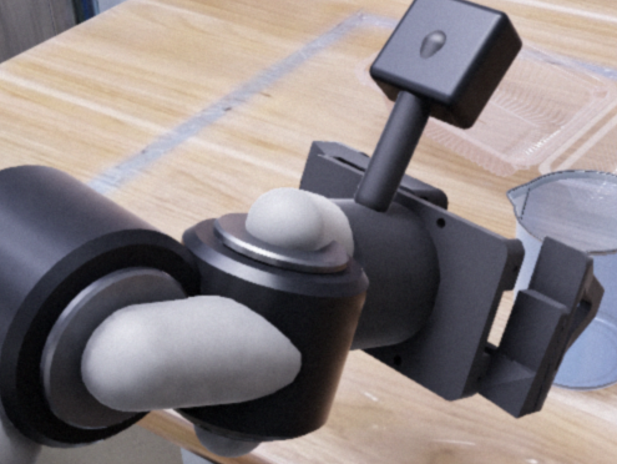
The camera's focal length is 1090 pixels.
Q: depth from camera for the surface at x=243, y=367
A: 29.5 centimeters
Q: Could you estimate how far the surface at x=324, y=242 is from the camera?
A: 32.8 centimeters
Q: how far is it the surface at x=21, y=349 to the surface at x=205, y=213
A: 45.3 centimeters
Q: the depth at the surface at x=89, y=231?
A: 28.1 centimeters
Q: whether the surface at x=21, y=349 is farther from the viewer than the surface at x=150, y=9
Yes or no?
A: No
